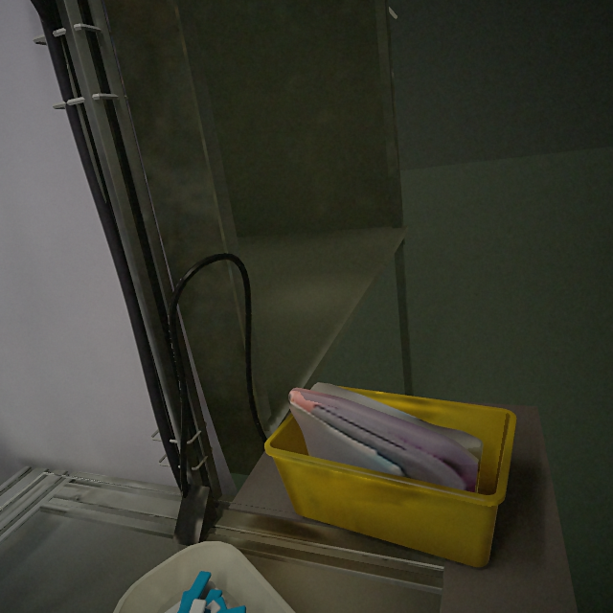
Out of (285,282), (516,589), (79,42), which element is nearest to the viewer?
(79,42)

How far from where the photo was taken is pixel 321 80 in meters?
1.556

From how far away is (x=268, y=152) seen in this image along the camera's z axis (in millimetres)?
1710

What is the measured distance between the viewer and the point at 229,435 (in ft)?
1.959

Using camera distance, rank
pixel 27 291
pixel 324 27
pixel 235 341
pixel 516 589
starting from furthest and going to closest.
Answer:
1. pixel 324 27
2. pixel 235 341
3. pixel 27 291
4. pixel 516 589

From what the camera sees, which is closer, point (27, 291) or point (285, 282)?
point (27, 291)

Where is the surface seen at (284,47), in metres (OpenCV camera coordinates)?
(-0.073, -0.878, 1.555)

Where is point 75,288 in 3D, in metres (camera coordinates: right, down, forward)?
(-0.220, -0.017, 0.437)

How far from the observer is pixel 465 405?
1.391ft

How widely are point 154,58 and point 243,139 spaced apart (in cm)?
133.9

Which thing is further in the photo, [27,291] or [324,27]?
[324,27]

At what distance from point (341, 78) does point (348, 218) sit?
0.471 meters

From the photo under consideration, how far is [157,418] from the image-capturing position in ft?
1.410

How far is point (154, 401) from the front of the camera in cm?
42.4

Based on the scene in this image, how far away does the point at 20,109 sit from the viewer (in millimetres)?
386

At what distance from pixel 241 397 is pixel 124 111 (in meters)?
0.344

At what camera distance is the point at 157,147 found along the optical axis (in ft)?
1.567

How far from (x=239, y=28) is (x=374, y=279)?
1076 mm

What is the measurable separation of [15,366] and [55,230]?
7.07 inches

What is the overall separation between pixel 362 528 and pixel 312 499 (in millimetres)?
49

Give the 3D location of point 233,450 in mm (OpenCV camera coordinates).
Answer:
(-97, 190, 605)

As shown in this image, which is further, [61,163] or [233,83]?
[233,83]

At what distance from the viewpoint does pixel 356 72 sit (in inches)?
59.46
